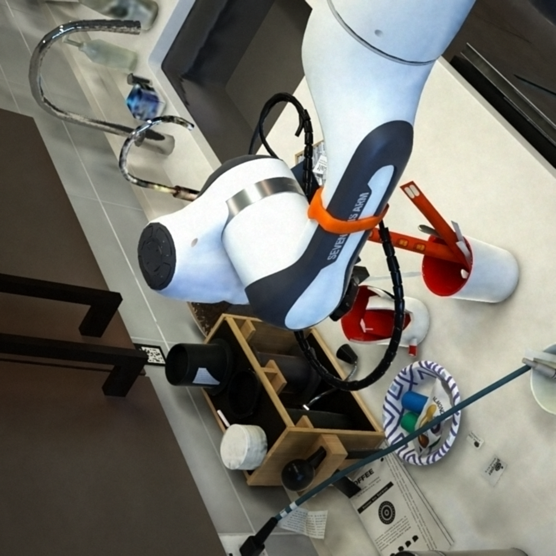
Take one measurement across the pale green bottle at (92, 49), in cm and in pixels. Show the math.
Real size ~ 18.3 cm
Opposite edges: (62, 39), (136, 64)
Size in the image = sqrt((136 - 62)**2 + (64 - 39)**2) = 78 px
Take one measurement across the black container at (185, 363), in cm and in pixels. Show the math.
Real size ~ 11.1 cm
Opposite edges: (165, 366), (234, 366)
Size in the image = 234 - 165 = 69 px
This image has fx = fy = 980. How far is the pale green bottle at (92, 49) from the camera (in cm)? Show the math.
Depth = focal length * real size / size in the image = 980 * 18.3 / 78 = 229.9 cm
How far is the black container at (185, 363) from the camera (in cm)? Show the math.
Depth = focal length * real size / size in the image = 980 * 11.1 / 69 = 157.7 cm
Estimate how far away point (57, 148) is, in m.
2.030
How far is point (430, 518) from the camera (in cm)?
143.9
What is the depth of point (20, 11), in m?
2.495
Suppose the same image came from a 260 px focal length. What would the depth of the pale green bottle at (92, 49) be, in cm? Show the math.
Depth = focal length * real size / size in the image = 260 * 18.3 / 78 = 61.0 cm
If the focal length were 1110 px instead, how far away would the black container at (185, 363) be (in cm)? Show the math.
Depth = focal length * real size / size in the image = 1110 * 11.1 / 69 = 178.6 cm
